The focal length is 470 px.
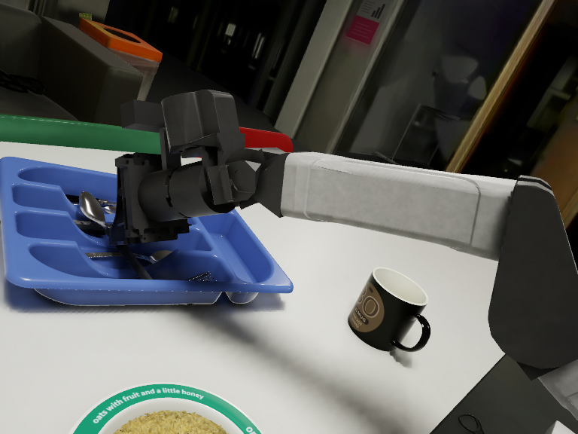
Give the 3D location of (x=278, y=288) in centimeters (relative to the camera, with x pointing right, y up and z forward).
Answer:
(-1.4, -9.6, 62.2)

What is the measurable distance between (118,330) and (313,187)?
10.68 inches

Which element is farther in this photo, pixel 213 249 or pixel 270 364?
pixel 213 249

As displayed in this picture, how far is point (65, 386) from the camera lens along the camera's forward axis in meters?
0.41

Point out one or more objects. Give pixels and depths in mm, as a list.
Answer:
- black mug [383, 291]: 652 mm
- silver spoon [88, 206]: 632 mm
- green-rimmed bowl [128, 401]: 367 mm

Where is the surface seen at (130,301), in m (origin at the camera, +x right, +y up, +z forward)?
(-0.181, -0.096, 0.531)

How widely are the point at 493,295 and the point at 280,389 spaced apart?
0.932 ft

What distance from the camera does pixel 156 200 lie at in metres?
0.49

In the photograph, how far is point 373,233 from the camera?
1.13m

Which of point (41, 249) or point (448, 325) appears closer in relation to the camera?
point (41, 249)

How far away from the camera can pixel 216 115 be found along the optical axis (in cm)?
44.1

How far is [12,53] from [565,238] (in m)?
2.40

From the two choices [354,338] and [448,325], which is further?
[448,325]

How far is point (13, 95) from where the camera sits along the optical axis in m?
1.92

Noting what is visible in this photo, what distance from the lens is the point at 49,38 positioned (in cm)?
213.5

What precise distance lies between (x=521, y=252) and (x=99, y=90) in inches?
74.65

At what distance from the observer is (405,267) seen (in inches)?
40.14

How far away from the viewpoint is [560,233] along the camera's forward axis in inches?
11.79
